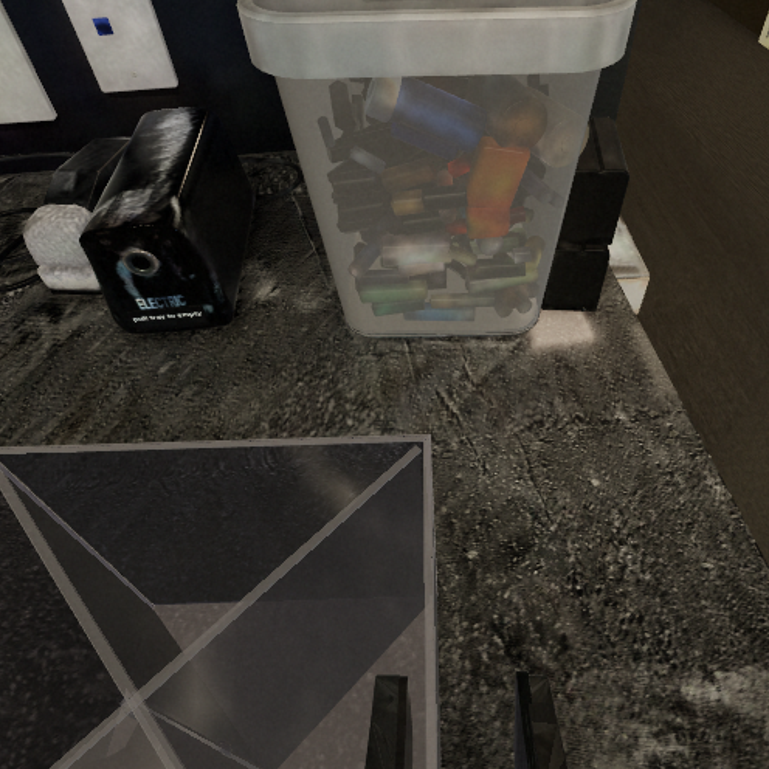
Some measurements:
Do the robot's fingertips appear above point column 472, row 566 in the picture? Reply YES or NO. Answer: NO
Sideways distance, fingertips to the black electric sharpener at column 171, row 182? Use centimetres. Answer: 19.0 to the left
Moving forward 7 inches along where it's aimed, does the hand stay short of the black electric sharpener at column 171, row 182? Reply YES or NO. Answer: YES
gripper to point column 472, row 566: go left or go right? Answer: right
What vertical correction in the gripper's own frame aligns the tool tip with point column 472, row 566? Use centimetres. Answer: 7.6 down
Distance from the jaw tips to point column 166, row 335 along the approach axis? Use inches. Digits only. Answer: 12.7
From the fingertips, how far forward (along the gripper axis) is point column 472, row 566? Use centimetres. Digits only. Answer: 17.8
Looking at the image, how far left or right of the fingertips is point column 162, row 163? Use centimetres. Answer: 20.4 to the left
